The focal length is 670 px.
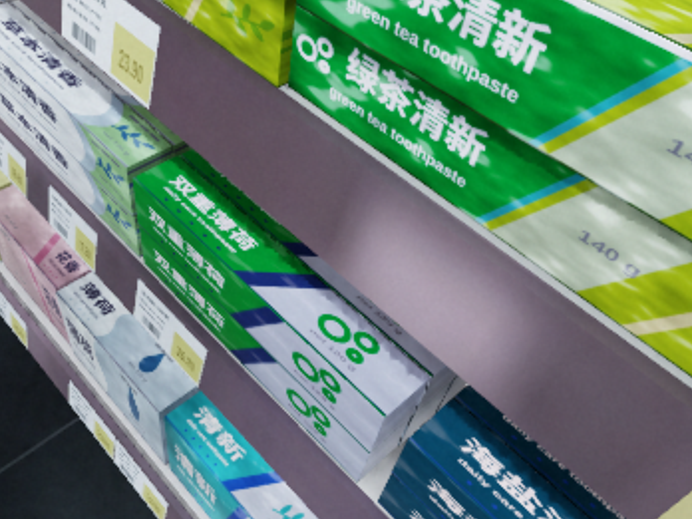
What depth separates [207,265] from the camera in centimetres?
42.3

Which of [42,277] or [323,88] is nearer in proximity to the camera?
[323,88]

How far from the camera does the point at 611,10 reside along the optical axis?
17.4 cm

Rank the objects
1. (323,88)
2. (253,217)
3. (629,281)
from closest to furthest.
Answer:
(629,281)
(323,88)
(253,217)

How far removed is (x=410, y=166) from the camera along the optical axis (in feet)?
0.84

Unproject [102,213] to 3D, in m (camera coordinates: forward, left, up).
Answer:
(0.525, 0.196, 0.037)

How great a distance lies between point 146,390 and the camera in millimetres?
579

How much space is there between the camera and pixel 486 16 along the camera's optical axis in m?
0.20

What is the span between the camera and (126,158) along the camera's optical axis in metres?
0.45

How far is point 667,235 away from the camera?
199 millimetres

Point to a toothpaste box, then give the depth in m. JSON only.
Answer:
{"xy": [651, 116], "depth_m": 0.181}

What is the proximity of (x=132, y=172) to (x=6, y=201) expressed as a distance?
0.33 meters

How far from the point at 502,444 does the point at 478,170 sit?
0.600 ft

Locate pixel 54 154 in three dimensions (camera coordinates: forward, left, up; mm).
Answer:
(539, 242, 87)

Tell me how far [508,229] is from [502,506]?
16.7 cm

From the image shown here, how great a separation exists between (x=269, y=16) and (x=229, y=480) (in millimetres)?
395

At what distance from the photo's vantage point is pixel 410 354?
0.38 metres

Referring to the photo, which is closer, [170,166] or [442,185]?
[442,185]
